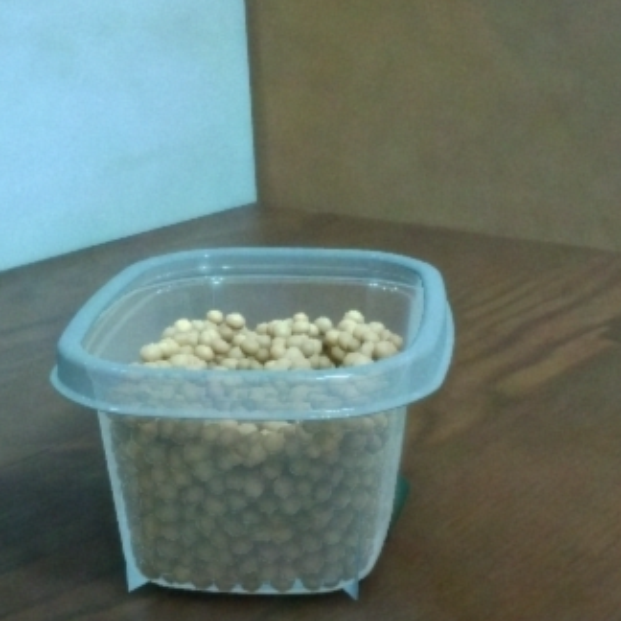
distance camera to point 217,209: 102.9 cm
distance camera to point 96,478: 56.2 cm
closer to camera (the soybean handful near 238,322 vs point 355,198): the soybean handful near 238,322
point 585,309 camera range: 77.9 cm
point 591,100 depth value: 89.1 cm
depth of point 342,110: 99.8 cm
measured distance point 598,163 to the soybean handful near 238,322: 39.8 cm
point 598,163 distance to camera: 90.0 cm
